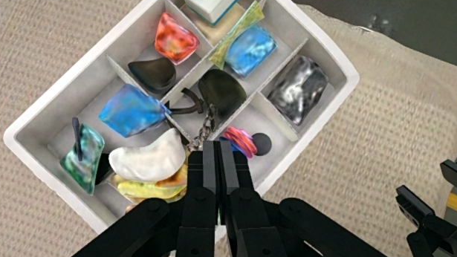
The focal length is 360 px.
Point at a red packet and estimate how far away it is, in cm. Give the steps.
Pixel: (173, 44)
Edges: (157, 27), (190, 54)
Apparent span = √((190 - 157)² + (54 - 27)²) = 43 px
Real span ≈ 3.1 cm
Depth = focal length · real span / apparent span = 360 · 3.1 / 43 = 26.0 cm
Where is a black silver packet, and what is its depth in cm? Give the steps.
Pixel: (312, 79)
Edges: (281, 111), (317, 64)
Apparent span = √((317 - 281)² + (111 - 64)²) = 59 px
Real span ≈ 4.7 cm
Depth = focal length · real span / apparent span = 360 · 4.7 / 59 = 28.7 cm
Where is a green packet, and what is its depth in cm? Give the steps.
Pixel: (74, 166)
Edges: (67, 173), (102, 138)
Apparent span = √((102 - 67)² + (173 - 138)²) = 49 px
Real span ≈ 3.5 cm
Depth = focal length · real span / apparent span = 360 · 3.5 / 49 = 25.7 cm
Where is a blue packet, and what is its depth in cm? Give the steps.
Pixel: (139, 108)
Edges: (111, 97), (154, 128)
Apparent span = √((154 - 111)² + (128 - 97)²) = 53 px
Real span ≈ 3.7 cm
Depth = focal length · real span / apparent span = 360 · 3.7 / 53 = 25.1 cm
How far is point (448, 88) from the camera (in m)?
0.491
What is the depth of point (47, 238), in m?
0.462
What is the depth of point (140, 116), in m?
0.248
